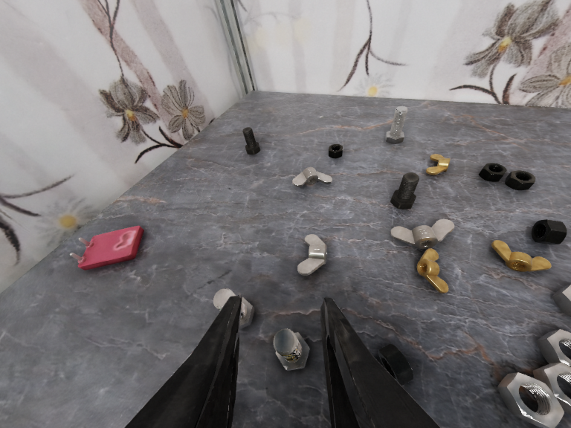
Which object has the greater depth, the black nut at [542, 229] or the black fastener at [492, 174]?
the black fastener
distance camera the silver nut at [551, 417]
12.9 centimeters
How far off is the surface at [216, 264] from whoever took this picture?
24.6 centimeters
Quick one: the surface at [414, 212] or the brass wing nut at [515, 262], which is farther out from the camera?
the surface at [414, 212]
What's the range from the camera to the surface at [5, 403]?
19.0 centimeters
